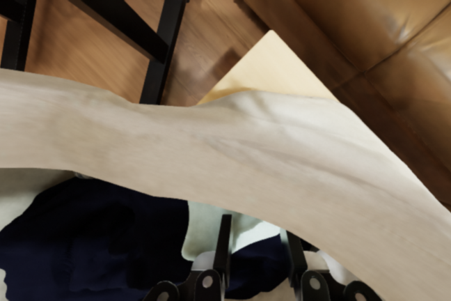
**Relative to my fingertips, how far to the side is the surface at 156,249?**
Left 3.6 in

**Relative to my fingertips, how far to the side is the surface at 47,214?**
Left 7.2 in

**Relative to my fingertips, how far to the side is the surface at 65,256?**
Left 7.5 in

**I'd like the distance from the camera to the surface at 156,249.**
5.8 in

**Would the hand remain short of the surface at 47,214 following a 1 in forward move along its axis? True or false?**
False

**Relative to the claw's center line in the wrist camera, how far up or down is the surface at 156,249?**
Down 1.7 in

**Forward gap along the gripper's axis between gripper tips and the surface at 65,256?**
0.5 in

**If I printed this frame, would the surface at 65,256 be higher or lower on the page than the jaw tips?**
Lower

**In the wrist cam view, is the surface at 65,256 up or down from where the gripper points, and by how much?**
Down 2.4 in

